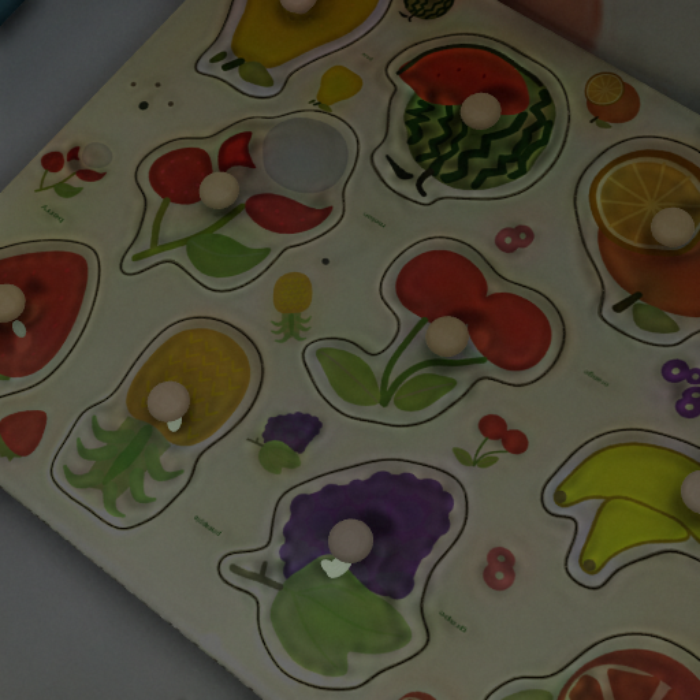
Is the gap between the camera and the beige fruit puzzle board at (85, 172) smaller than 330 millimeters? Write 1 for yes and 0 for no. 0
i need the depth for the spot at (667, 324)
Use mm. About 427 millimeters
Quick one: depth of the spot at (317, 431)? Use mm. About 428 millimeters
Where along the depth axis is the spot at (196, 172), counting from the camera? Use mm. About 467 millimeters
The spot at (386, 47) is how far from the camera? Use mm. About 477 millimeters
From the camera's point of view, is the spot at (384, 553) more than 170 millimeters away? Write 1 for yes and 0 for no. 1
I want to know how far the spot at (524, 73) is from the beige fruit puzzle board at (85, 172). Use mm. About 137 millimeters
